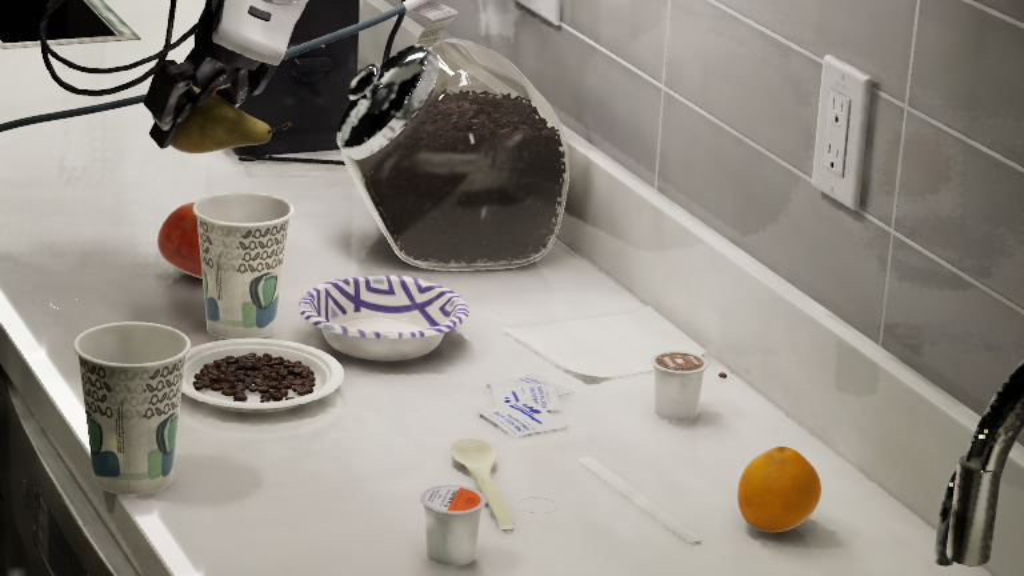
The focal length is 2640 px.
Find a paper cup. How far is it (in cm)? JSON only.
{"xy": [126, 426], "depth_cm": 201.5}
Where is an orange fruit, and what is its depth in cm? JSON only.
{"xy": [782, 500], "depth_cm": 201.0}
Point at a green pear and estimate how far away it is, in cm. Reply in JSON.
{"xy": [210, 122], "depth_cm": 242.3}
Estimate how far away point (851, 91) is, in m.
2.124
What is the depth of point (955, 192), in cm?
201.9
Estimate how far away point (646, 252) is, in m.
2.471
